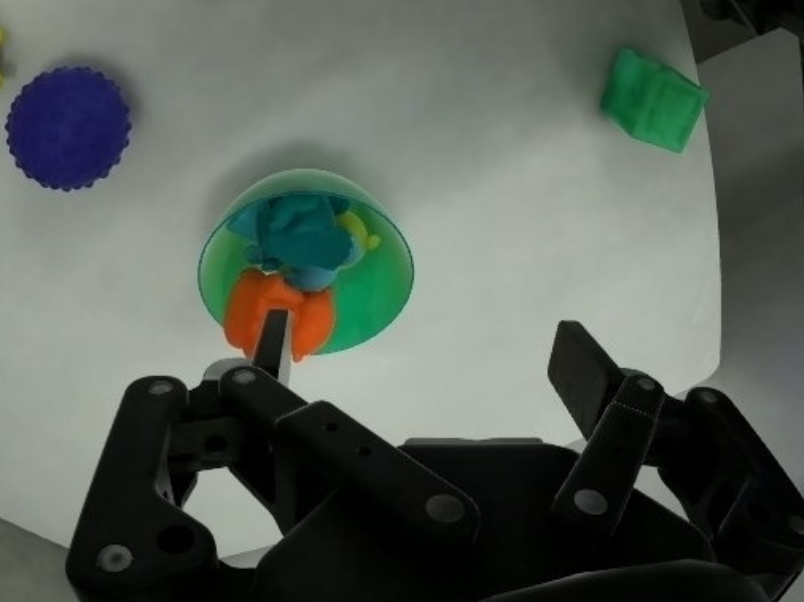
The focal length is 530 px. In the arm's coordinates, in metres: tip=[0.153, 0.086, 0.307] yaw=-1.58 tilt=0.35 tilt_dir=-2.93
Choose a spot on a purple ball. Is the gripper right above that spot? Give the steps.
Purple ball: at (59, 145)
Where the gripper would land: (352, 77)
Offset right in the image: about -0.182 m
Offset up in the image: about -0.003 m
Image right, in the arm's axes = (cos(yaw), sin(yaw)) = (cos(-1.58), sin(-1.58)) = (-0.009, -1.000)
Image up, in the arm's axes = (-sin(yaw), cos(yaw)) = (1.000, -0.009)
Move = offset right * image right + offset up * image up = -0.182 * (-0.009, -1.000) + (-0.003) * (1.000, -0.009) = (-0.001, 0.182) m
Goal = tip + move = (0.153, 0.086) + (-0.001, 0.182) = (0.152, 0.268) m
Distance to move = sqrt((-0.001)^2 + 0.182^2) = 0.182 m
Lined up (within 0.02 m)? 0.182 >= 0.02, so no
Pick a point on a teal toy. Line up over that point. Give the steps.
Teal toy: at (300, 215)
Where the gripper would land: (352, 77)
Offset right in the image: about -0.038 m
Offset up in the image: about -0.055 m
Image right, in the arm's axes = (cos(yaw), sin(yaw)) = (cos(-1.58), sin(-1.58)) = (-0.009, -1.000)
Image up, in the arm's axes = (-sin(yaw), cos(yaw)) = (1.000, -0.009)
Move = offset right * image right + offset up * image up = -0.038 * (-0.009, -1.000) + (-0.055) * (1.000, -0.009) = (-0.055, 0.038) m
Goal = tip + move = (0.153, 0.086) + (-0.055, 0.038) = (0.098, 0.124) m
Distance to move = sqrt((-0.055)^2 + 0.038^2) = 0.067 m
Lined up to begin with (within 0.02 m)? 0.067 >= 0.02, so no
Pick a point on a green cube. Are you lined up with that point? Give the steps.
Green cube: at (632, 85)
Where the gripper would land: (352, 77)
Offset right in the image: about 0.199 m
Offset up in the image: about 0.027 m
Image right, in the arm's axes = (cos(yaw), sin(yaw)) = (cos(-1.58), sin(-1.58)) = (-0.009, -1.000)
Image up, in the arm's axes = (-sin(yaw), cos(yaw)) = (1.000, -0.009)
Move = offset right * image right + offset up * image up = 0.199 * (-0.009, -1.000) + 0.027 * (1.000, -0.009) = (0.025, -0.199) m
Goal = tip + move = (0.153, 0.086) + (0.025, -0.199) = (0.178, -0.113) m
Distance to move = sqrt(0.025^2 + (-0.199)^2) = 0.201 m
Lined up (within 0.02 m)? 0.201 >= 0.02, so no
